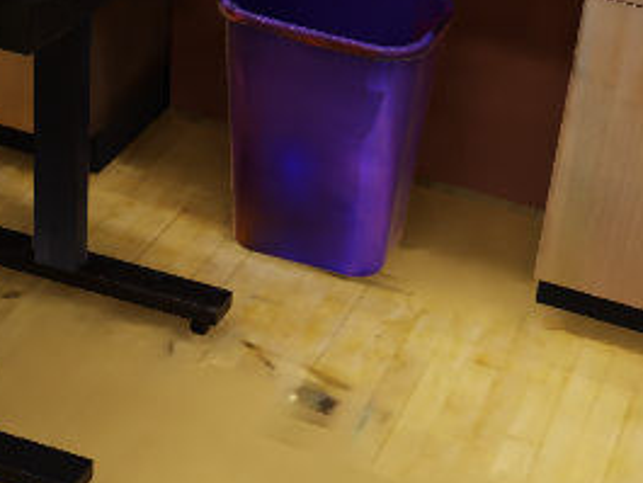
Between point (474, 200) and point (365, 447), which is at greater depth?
point (474, 200)

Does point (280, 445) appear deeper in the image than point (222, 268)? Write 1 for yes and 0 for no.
0

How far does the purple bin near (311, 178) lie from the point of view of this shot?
2.75m

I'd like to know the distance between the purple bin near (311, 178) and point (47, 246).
0.47m

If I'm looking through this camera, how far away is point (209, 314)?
2.62m

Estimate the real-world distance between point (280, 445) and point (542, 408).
0.45m

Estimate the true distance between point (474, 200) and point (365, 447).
0.79m

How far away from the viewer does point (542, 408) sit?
2.58m

